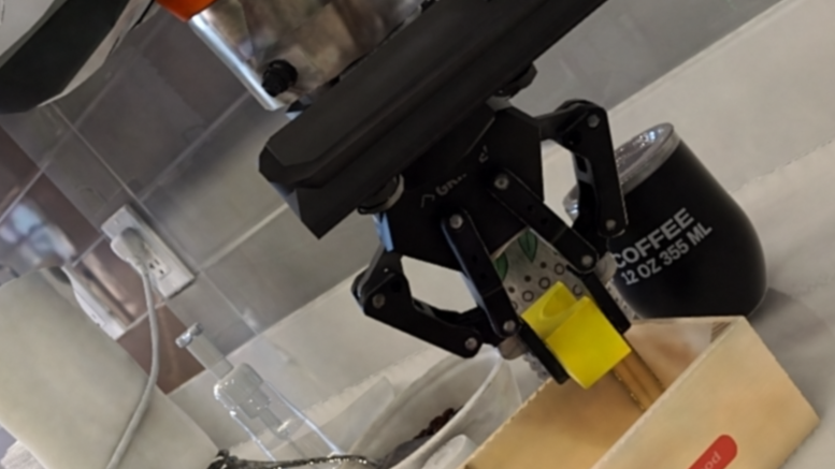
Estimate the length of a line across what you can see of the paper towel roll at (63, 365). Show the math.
Actual size ≈ 14.4 cm
Edge pixels: (1, 425), (102, 329)
Size in pixels = √((102 − 1)² + (425 − 329)²) = 139 px
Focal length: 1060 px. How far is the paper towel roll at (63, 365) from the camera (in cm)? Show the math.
Distance from the camera = focal length × actual size / size in pixels = 1060 × 14.4 / 139 = 109.8 cm
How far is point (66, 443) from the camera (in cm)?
111.2
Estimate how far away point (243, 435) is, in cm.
139.9
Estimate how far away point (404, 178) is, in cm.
42.0
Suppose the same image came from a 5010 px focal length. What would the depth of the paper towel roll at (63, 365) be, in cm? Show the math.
Distance from the camera = focal length × actual size / size in pixels = 5010 × 14.4 / 139 = 519.0 cm
